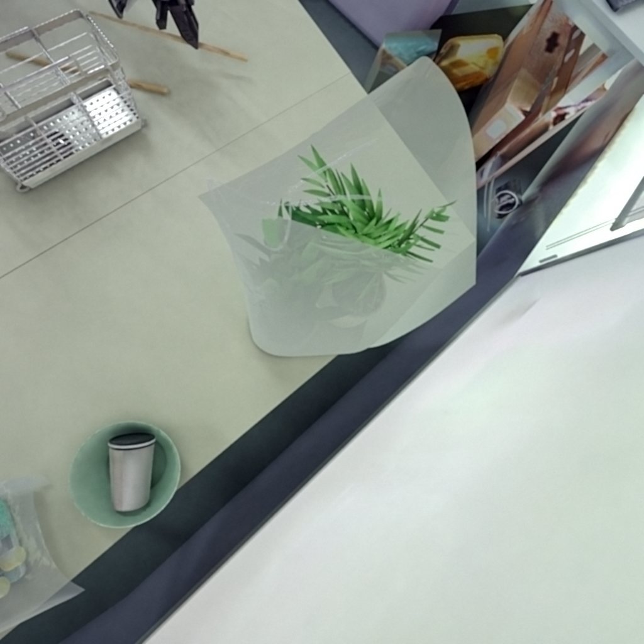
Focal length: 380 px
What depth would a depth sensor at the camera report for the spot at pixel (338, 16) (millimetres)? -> 1645mm
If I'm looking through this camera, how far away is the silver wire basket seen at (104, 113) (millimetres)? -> 588mm
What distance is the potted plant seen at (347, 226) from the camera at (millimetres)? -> 434mm
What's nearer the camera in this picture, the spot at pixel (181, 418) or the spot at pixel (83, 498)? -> the spot at pixel (83, 498)
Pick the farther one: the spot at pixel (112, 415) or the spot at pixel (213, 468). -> the spot at pixel (213, 468)
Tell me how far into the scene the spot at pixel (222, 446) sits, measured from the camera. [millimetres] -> 581mm
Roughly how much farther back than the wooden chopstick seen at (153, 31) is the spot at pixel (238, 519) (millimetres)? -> 465mm
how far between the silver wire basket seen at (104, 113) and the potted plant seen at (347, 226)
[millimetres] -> 454mm
